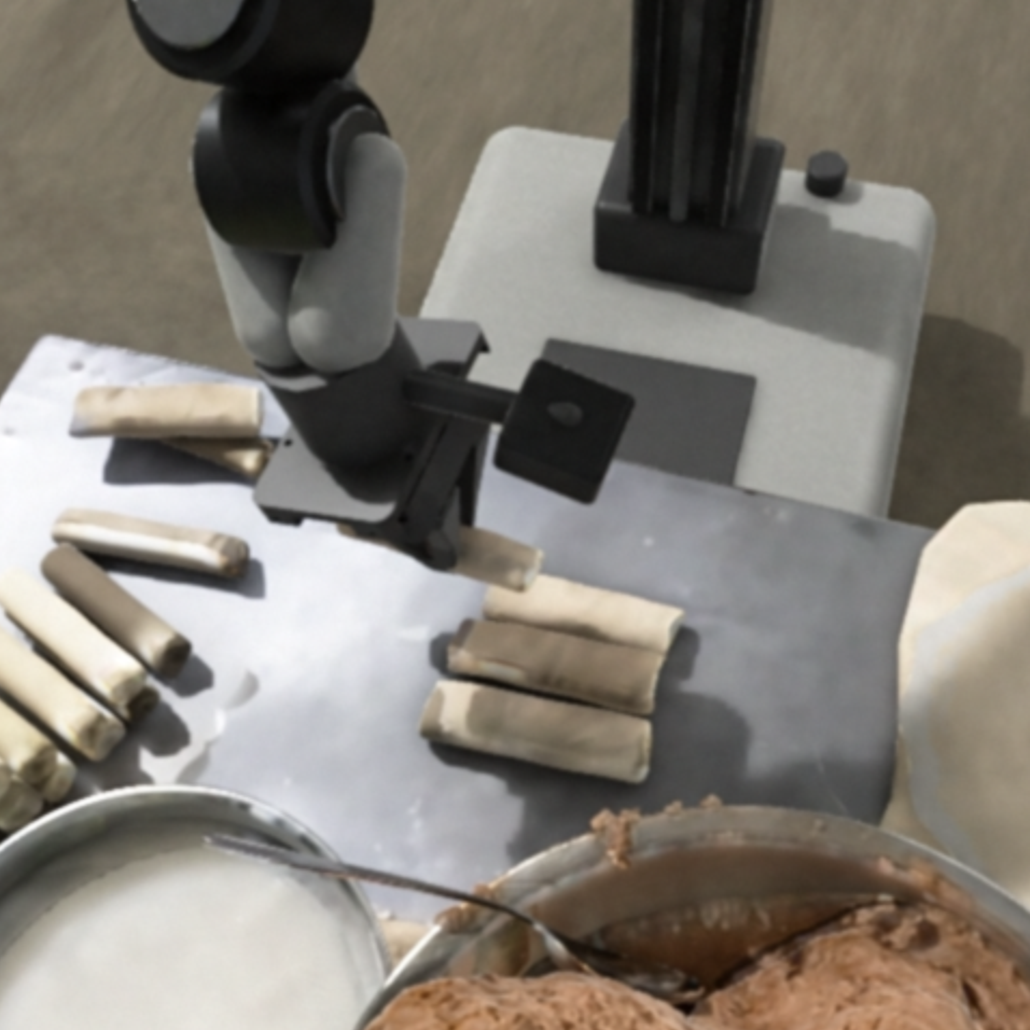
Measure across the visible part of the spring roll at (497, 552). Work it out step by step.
Actual span ≈ 2.3 cm
Edges: (487, 583), (504, 534)
Span in pixels = √((504 - 487)² + (583 - 534)²) = 52 px
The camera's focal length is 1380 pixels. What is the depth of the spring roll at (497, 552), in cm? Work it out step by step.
Depth = focal length · actual span / span in pixels = 1380 · 2.3 / 52 = 61.0 cm
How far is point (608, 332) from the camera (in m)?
1.298
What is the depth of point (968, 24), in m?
1.771
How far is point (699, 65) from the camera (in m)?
1.110
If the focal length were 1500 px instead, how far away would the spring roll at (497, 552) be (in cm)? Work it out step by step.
Depth = focal length · actual span / span in pixels = 1500 · 2.3 / 52 = 66.3 cm
